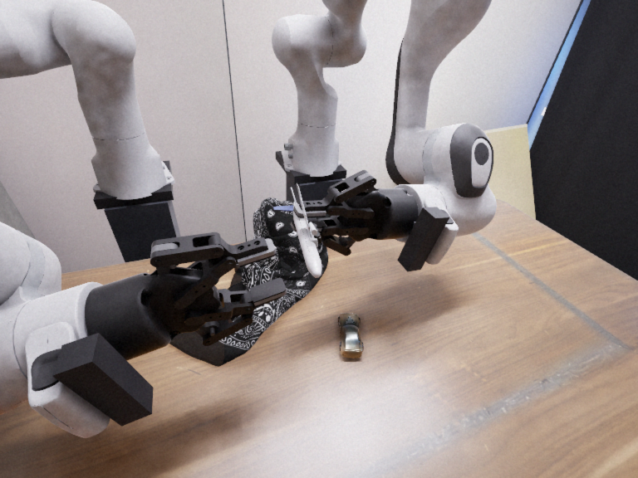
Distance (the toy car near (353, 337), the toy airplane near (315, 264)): 20.1 cm
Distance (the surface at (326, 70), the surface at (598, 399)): 132.7 cm
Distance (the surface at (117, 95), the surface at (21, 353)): 58.0 cm
